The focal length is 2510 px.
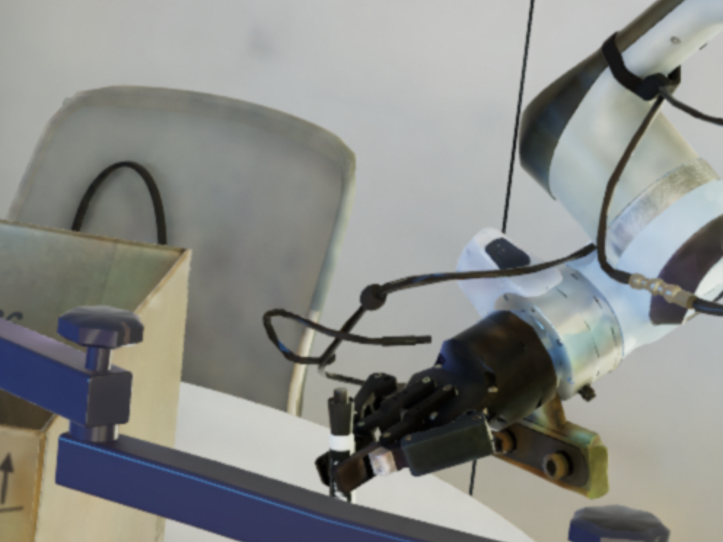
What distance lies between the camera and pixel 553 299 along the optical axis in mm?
1747

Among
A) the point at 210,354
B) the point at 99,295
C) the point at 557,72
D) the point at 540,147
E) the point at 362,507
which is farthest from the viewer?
the point at 557,72

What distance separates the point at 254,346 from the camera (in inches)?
104.57

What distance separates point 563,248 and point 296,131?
92.6 centimetres

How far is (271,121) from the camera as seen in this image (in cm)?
269.0

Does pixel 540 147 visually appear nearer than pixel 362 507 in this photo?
No

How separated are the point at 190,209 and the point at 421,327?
99.9cm

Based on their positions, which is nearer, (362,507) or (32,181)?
(362,507)

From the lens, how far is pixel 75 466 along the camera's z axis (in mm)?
957

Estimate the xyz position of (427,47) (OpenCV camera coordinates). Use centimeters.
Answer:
(9.5, -32.0, 360.5)

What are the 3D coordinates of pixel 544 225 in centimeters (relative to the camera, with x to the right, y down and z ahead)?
(25.7, -6.4, 353.0)

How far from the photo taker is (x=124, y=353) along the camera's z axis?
1.750m

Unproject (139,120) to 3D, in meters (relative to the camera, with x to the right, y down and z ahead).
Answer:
(-0.244, -0.166, 2.759)

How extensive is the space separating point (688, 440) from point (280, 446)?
1219 millimetres

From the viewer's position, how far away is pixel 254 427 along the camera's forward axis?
7.830 ft

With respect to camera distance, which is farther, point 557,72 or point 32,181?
point 557,72

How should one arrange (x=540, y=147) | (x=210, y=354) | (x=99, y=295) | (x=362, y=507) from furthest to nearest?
(x=210, y=354) → (x=99, y=295) → (x=540, y=147) → (x=362, y=507)

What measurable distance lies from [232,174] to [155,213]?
94 mm

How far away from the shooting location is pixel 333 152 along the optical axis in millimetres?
2624

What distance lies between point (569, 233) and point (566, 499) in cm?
38.2

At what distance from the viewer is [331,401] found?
5.547 ft

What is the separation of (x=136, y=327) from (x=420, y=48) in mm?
2694

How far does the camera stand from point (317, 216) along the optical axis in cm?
262.8
